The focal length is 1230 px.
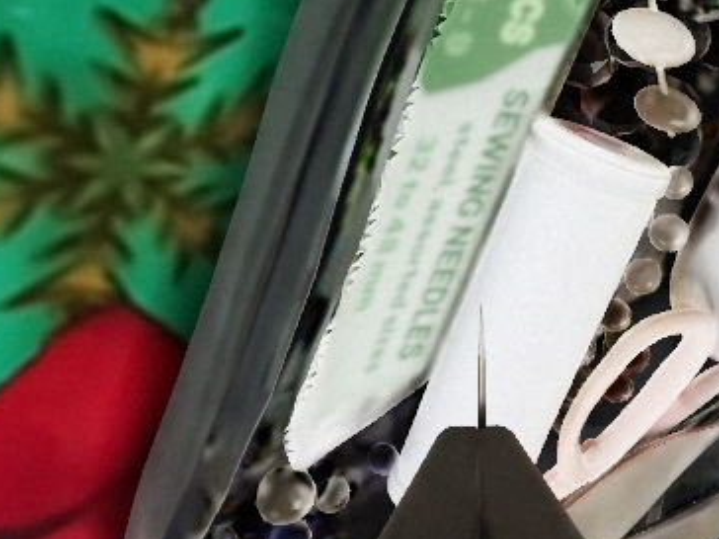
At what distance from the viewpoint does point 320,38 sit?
12.8 cm

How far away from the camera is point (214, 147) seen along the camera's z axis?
150 mm

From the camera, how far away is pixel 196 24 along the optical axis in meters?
0.143

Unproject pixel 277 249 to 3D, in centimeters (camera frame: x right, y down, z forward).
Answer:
(-0.8, -0.2, 12.8)

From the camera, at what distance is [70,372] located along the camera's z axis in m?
0.153

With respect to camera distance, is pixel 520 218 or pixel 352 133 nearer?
pixel 352 133

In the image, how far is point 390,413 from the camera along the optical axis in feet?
0.603

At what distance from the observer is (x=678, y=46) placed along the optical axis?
148 millimetres

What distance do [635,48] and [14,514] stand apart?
0.097 meters

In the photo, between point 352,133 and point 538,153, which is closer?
point 352,133

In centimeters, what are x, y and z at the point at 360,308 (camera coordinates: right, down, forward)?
(0.0, 0.5, 14.7)

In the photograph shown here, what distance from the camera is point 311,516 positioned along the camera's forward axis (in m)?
0.185

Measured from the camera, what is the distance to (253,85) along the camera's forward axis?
150mm

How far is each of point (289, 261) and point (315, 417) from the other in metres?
0.033

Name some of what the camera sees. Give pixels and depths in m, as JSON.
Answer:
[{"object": "bead strand", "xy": [666, 40], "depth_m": 0.147}, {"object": "pink-handled small scissors", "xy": [654, 403], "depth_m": 0.180}]

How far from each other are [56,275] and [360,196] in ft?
0.133

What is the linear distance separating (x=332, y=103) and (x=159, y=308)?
0.046 meters
